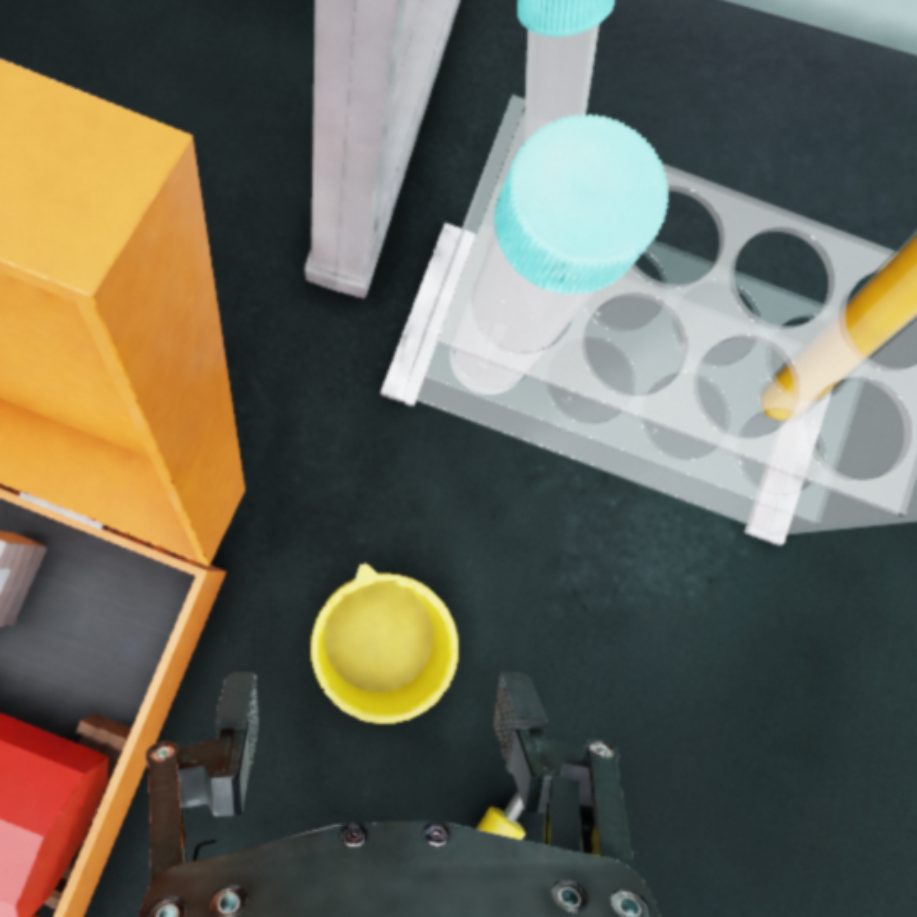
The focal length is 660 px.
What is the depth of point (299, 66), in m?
0.27
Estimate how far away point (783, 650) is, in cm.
26.1
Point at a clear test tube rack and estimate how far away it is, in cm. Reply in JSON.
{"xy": [696, 377], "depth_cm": 19.1}
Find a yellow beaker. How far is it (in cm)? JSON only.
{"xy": [385, 665], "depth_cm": 25.2}
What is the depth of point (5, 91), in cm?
9.1
